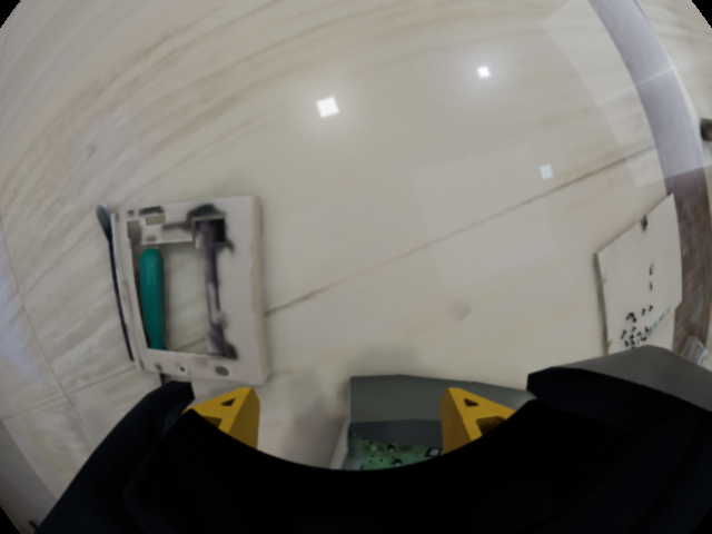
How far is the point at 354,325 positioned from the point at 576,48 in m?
0.340

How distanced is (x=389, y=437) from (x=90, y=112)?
0.388 m

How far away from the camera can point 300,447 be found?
0.779 ft

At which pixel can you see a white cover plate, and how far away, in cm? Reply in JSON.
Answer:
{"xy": [643, 254], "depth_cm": 20.3}

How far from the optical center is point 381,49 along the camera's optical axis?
0.180m

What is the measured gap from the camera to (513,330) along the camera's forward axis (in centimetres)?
22.0

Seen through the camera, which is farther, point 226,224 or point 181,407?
point 226,224

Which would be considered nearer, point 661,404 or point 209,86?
point 661,404

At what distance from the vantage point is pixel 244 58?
0.588ft

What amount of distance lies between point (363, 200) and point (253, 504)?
7.76 inches

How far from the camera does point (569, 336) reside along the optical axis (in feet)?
0.730

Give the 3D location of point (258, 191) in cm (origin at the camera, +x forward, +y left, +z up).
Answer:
(19.9, 6.9, 5.4)

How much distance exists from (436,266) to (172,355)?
0.216 metres

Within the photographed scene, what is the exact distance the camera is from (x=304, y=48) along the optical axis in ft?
0.589

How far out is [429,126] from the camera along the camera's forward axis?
7.55 inches

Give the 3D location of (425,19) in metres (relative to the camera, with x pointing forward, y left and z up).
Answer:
(0.175, -0.056, 0.199)

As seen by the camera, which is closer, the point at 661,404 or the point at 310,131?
the point at 661,404

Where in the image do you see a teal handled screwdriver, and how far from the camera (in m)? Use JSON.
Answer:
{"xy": [149, 256], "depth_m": 0.186}

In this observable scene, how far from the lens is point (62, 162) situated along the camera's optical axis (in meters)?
0.186
